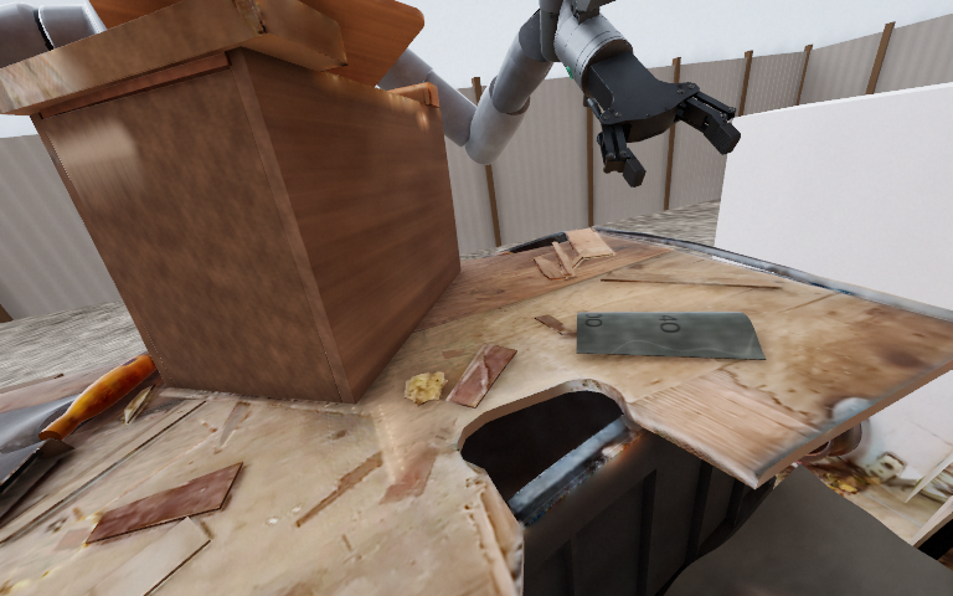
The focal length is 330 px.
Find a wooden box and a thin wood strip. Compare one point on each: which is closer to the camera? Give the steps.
Wooden box: pixel (312, 234), depth ≈ 19.2 cm
Thin wood strip: pixel (736, 281), depth ≈ 29.4 cm
Compare the depths: 19.2 < 29.4
Closer to the camera: wooden box
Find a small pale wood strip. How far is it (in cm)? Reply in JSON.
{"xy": [161, 558], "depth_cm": 15.4}
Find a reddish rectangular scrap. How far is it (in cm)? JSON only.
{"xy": [477, 391], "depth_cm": 22.1}
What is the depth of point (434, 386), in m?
0.23
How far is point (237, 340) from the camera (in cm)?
23.7
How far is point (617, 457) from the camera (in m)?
0.18
